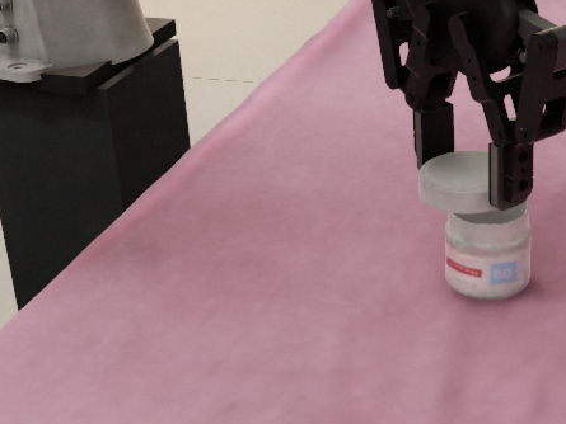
[INFO] depth at the spot at column 433, row 79: 0.60 m.
[INFO] depth at the spot at column 113, row 240: 0.70 m.
[INFO] depth at the spot at column 321, row 316: 0.61 m.
[INFO] depth at the spot at column 286, row 373: 0.56 m.
[INFO] depth at the spot at column 48, row 102: 0.99 m.
[INFO] depth at the spot at column 321, row 152: 0.80 m.
[INFO] Euclidean the spot at column 113, row 240–the spot at column 48, row 102: 0.33 m.
